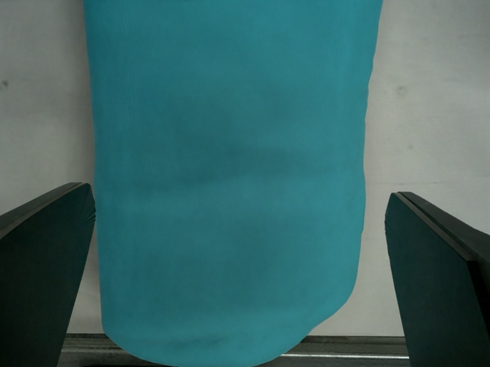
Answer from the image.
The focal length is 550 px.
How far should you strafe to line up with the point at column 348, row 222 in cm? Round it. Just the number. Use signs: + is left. -4
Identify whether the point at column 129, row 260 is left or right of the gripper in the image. left
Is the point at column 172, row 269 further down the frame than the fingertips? yes
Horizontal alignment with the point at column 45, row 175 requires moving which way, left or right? left
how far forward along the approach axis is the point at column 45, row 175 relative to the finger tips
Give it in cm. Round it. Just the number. 6
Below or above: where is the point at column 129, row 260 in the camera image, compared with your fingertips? below
